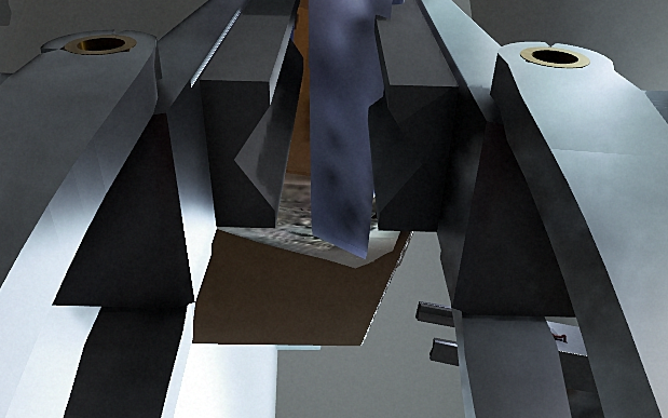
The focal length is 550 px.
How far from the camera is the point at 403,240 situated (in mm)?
494

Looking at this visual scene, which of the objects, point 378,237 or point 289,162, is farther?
point 378,237

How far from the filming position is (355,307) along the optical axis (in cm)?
71.2

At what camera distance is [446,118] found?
0.06 metres

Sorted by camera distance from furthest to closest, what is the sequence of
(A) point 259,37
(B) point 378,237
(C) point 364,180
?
(B) point 378,237 > (C) point 364,180 > (A) point 259,37

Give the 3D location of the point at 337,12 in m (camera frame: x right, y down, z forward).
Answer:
(0.001, -0.033, 0.093)

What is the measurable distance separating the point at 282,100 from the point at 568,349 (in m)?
0.57

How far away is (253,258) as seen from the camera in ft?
1.83

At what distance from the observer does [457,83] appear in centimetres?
6.0

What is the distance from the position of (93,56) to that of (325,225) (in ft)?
0.29

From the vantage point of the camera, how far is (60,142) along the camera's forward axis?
0.107 feet

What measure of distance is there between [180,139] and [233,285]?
0.61 m

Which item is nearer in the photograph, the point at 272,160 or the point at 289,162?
the point at 272,160

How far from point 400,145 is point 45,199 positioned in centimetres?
5.3

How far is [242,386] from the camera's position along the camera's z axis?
1.80 m

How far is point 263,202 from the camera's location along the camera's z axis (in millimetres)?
67

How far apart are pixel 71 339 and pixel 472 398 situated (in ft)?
1.82

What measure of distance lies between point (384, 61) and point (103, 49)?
0.03 meters

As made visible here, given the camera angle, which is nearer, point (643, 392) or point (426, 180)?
point (643, 392)

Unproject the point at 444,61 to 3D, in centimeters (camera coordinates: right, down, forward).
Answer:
(1.3, -1.8, 6.7)

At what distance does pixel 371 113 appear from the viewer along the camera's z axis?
0.305 feet

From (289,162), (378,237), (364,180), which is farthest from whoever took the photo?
(378,237)

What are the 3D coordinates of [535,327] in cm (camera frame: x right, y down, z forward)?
(2.2, 1.3, 5.8)
